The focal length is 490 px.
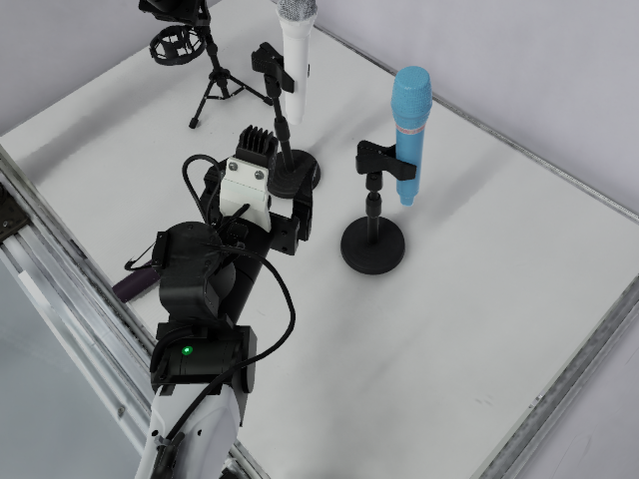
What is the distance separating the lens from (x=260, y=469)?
2.308ft

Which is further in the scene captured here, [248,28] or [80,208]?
[248,28]

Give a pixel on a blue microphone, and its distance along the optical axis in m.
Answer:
(413, 95), 0.509 m

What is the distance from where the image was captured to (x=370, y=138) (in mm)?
963

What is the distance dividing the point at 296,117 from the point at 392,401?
0.451 metres

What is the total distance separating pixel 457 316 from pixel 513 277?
0.385 feet

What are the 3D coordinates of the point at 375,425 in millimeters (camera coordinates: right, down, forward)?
(81, 266, 695)

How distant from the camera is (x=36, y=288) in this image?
0.836 meters

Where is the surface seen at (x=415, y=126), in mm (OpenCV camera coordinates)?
(109, -128, 547)

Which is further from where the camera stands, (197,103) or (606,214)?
(197,103)

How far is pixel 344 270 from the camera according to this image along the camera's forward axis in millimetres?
821

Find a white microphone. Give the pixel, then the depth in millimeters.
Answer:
(302, 22), 581 millimeters

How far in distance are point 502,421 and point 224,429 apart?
18.37 inches

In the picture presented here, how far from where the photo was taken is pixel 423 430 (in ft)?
2.251

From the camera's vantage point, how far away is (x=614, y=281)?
773 millimetres

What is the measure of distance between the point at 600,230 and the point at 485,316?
261mm

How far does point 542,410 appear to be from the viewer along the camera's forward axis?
703mm

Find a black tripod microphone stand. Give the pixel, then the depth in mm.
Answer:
[174,59], 802 mm

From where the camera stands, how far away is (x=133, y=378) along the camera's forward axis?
2.443 feet

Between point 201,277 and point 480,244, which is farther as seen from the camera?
point 480,244
